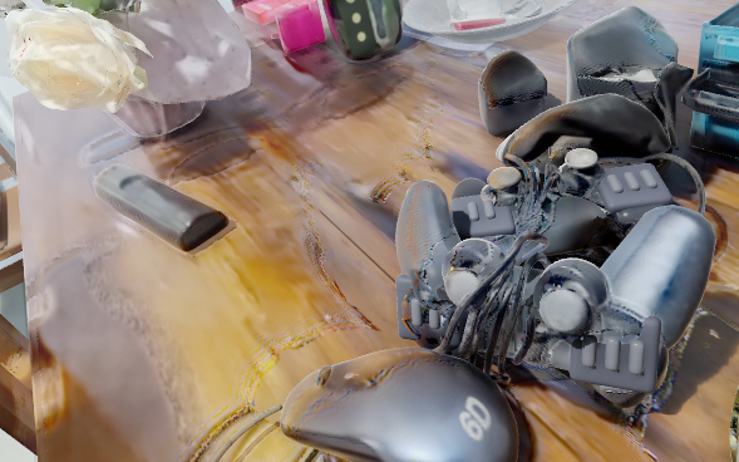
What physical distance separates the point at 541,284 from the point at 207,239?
293 millimetres

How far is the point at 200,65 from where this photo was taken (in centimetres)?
54.0

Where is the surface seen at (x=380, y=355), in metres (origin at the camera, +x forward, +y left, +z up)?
(0.258, -0.006, -0.062)

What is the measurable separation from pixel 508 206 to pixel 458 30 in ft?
1.095

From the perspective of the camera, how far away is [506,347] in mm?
244

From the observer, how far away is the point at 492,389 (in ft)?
0.791

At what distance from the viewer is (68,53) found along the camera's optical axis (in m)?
0.416

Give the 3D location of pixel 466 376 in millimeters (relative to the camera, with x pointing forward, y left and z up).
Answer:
(242, -46, -68)

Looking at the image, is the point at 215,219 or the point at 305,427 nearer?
the point at 305,427

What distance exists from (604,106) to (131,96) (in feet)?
1.594

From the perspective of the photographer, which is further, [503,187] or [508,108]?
[508,108]

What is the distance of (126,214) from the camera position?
485 millimetres

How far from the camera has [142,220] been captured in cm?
46.4

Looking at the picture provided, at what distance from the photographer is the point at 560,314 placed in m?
0.215

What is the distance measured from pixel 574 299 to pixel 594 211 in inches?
4.11

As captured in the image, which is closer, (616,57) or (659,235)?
(659,235)

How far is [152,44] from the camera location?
50.9 cm
